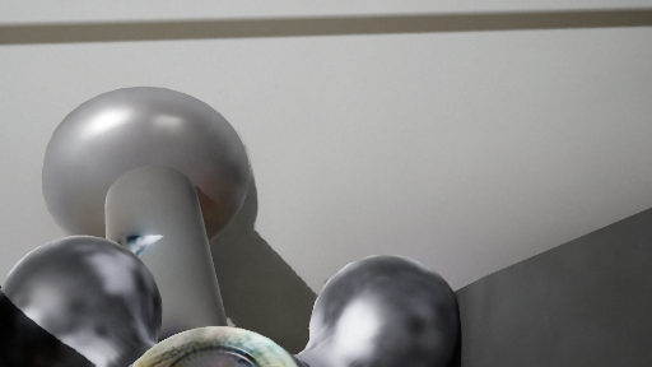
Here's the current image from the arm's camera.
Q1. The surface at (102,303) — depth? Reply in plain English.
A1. Depth: 0.064 meters.

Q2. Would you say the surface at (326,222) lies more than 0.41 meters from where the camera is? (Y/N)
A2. N

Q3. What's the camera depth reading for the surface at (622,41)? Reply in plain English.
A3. Roughly 0.181 meters from the viewpoint.

